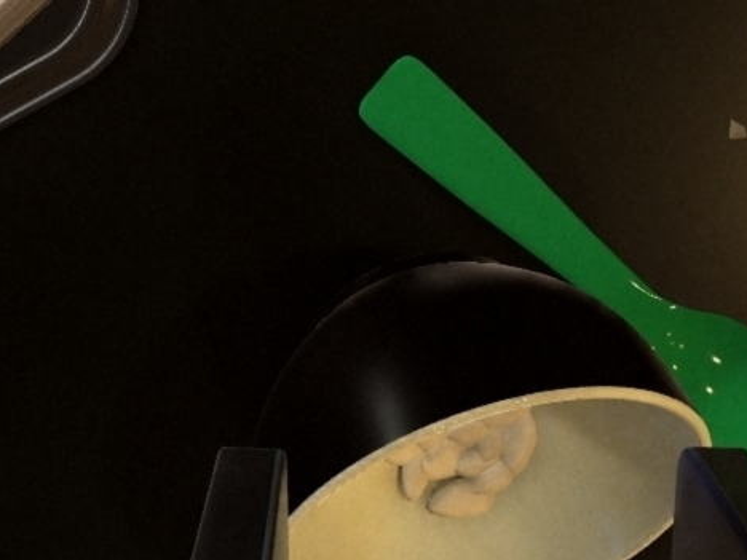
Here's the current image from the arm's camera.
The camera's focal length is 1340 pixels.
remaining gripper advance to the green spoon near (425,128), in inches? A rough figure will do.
9in more.
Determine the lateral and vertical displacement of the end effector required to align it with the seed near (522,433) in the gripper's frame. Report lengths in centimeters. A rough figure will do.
You'd move 3cm right and 7cm down.
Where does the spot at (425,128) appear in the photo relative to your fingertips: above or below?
The spot at (425,128) appears above the fingertips in the photo.
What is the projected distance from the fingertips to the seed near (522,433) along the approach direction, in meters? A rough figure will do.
Something like 0.21m.
